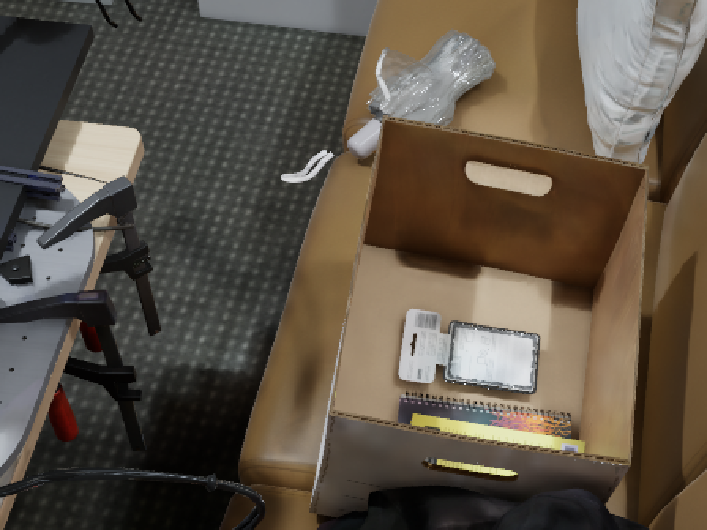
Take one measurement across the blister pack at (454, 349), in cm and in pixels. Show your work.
Physical size ≈ 17.1 cm
Edges: (402, 343), (537, 361)
Apparent size = √((537 − 402)² + (361 − 343)²) = 136 px
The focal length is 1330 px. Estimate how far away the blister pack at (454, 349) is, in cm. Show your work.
Distance = focal length × physical size / apparent size = 1330 × 17.1 / 136 = 167.2 cm
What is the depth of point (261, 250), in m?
2.417
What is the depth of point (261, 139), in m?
2.583
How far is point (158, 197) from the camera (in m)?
2.481
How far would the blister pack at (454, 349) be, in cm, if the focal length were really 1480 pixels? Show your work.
Distance = focal length × physical size / apparent size = 1480 × 17.1 / 136 = 186.1 cm
